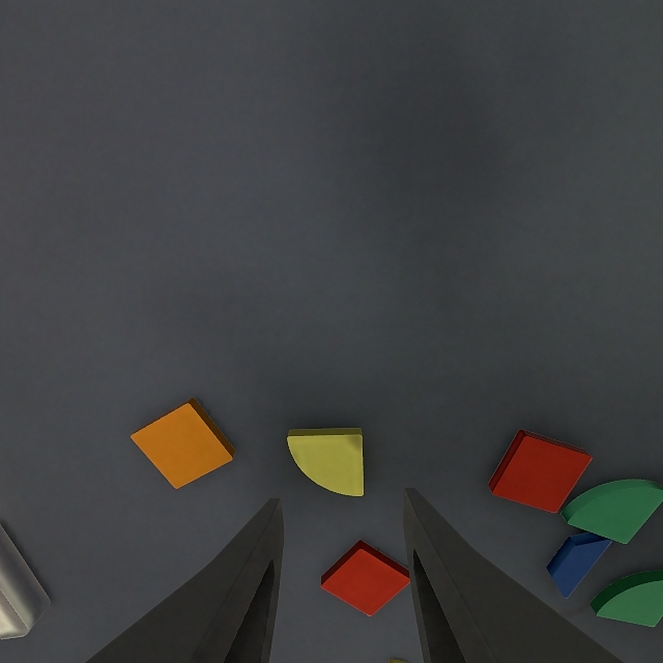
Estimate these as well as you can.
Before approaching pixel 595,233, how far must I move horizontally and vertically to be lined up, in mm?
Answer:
The move is 70mm right and 74mm up.
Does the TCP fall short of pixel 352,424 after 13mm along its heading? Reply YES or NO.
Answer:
YES.
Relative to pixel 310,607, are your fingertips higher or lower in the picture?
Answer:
In the picture, the fingertips appear higher than pixel 310,607.
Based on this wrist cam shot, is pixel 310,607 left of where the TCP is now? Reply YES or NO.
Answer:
YES.
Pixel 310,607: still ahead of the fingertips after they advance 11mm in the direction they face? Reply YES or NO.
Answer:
YES.
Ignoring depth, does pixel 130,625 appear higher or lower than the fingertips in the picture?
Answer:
In the picture, pixel 130,625 appears lower than the fingertips.
